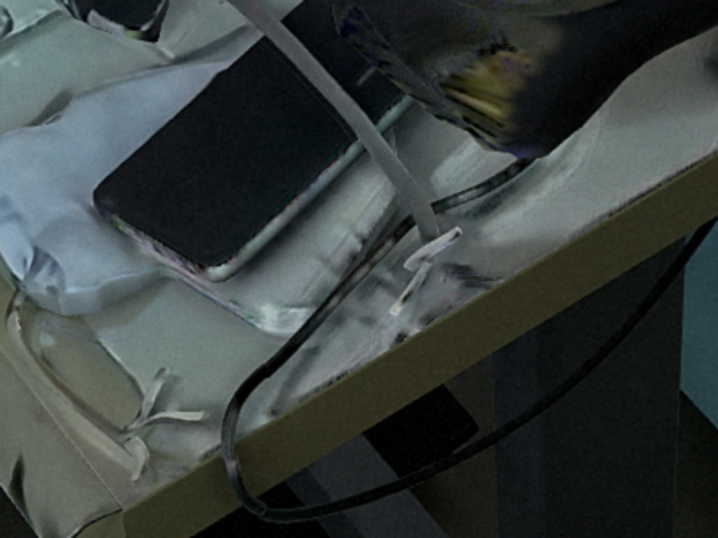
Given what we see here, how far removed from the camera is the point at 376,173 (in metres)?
1.189

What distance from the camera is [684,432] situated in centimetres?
200.9

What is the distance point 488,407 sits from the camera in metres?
2.029

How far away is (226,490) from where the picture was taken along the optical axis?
1.146 metres

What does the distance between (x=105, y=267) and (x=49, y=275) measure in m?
0.021

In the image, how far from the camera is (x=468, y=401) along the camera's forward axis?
203.3 cm

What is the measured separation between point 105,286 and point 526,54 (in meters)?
0.197

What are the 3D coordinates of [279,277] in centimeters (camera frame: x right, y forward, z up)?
(-2.9, 116.7, -0.3)

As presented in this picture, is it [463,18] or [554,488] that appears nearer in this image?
[463,18]

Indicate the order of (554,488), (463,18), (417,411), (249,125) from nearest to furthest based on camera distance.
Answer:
(463,18) → (249,125) → (554,488) → (417,411)

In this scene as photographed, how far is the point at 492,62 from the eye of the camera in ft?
3.474

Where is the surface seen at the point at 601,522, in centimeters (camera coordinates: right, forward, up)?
(11.4, 148.5, -12.0)

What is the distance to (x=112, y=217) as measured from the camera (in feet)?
3.864

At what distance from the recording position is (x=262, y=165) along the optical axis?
118.4 centimetres

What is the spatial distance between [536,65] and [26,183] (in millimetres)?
227

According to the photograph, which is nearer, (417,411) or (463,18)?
(463,18)

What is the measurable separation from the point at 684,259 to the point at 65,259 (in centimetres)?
26.8
